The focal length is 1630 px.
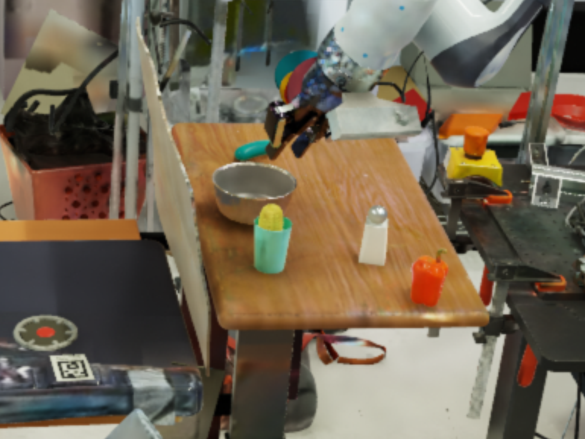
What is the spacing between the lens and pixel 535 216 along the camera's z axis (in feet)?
8.01

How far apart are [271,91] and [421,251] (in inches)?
65.39

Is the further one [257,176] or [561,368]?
[257,176]

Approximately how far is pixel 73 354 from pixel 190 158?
445mm

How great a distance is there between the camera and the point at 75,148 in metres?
3.74

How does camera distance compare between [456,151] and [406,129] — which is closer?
[406,129]

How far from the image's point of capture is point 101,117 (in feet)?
12.80

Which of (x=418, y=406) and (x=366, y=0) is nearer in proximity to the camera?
(x=366, y=0)

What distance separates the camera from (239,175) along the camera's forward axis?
91.23 inches

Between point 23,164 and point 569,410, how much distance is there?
4.302 ft

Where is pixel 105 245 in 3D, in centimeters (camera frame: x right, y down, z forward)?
(-27.2, 3.8, 236.8)

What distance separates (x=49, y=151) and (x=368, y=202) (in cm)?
152.5

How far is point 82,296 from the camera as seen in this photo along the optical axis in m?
2.23

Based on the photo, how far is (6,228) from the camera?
2497 mm

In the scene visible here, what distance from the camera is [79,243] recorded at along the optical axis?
2.36 meters

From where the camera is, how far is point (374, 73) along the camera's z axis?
201.4 cm

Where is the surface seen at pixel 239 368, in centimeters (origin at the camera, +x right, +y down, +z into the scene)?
(-6.9, 19.3, 210.4)
